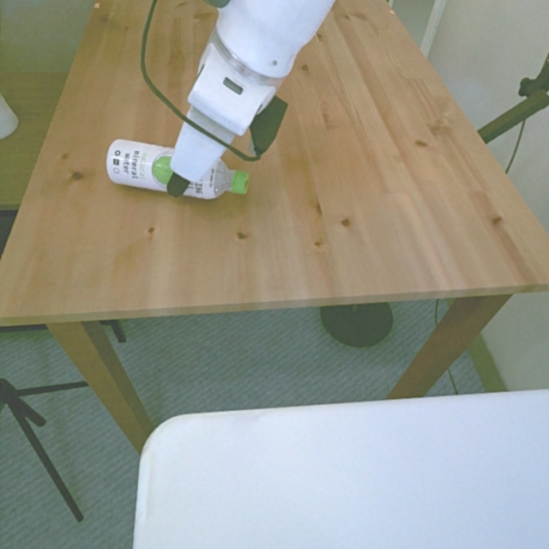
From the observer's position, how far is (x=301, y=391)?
3.979 feet

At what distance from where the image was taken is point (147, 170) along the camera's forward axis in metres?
0.567

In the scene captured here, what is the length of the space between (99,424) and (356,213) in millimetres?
922

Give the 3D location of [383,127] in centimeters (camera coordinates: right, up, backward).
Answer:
(19.5, 26.2, -74.8)

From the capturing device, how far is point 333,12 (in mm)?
1050

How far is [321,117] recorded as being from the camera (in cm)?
75.7

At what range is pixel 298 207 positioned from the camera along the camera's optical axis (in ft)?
1.999

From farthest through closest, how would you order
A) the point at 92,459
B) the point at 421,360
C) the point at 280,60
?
1. the point at 92,459
2. the point at 421,360
3. the point at 280,60

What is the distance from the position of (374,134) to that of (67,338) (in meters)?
0.590

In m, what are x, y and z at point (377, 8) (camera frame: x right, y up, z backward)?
(0.266, 0.686, -1.083)

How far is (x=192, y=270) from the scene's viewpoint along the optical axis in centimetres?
52.7

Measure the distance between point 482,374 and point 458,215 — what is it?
822 millimetres

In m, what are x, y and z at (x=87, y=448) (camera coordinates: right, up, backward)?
(-0.482, -0.449, -1.086)

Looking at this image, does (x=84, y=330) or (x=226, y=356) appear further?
(x=226, y=356)

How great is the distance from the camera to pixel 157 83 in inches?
31.33

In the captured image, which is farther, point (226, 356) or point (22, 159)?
point (226, 356)

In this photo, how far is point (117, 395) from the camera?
757 millimetres

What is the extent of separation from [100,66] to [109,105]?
0.143 metres

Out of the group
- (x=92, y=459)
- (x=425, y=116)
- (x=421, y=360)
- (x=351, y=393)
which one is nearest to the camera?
(x=425, y=116)

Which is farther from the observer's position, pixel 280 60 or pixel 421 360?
pixel 421 360

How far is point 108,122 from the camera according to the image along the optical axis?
71.1cm

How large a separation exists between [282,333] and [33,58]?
1.200 meters

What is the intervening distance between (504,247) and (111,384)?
654 millimetres
